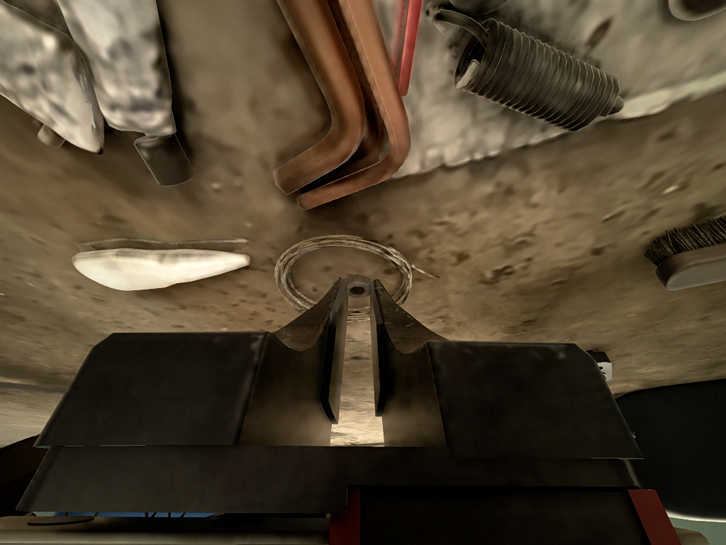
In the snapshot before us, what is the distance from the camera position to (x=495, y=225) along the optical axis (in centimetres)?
14.1

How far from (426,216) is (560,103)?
67 mm

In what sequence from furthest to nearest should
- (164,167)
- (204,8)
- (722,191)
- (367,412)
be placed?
1. (367,412)
2. (722,191)
3. (164,167)
4. (204,8)

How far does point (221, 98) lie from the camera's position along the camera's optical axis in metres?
0.098

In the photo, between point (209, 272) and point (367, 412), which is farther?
point (367, 412)

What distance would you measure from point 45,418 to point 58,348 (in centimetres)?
55.3

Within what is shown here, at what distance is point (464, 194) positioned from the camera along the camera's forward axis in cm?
12.7

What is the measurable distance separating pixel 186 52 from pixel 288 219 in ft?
0.235

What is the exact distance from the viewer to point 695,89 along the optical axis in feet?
0.300

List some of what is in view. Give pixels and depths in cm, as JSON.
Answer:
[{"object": "dark coil spring", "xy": [572, 91], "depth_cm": 7.8}, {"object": "large hex key", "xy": [387, 101], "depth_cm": 8.4}, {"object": "wooden brush", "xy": [707, 253], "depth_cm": 12.7}, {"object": "nut", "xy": [352, 290], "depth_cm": 14.5}, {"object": "crumpled tube", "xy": [122, 47], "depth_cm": 7.9}, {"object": "copper-coloured hex key", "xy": [324, 62], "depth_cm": 7.8}]

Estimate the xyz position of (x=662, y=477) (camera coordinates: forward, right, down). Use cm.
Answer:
(31.0, 34.1, 23.3)

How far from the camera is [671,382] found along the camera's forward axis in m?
0.327

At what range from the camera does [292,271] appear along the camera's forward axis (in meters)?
0.176

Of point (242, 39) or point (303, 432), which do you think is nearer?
point (303, 432)

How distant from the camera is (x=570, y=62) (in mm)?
76

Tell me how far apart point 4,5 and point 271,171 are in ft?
0.264

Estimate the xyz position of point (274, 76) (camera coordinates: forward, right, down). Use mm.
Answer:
(92, -30, -66)

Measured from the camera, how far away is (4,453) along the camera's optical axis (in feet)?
1.144
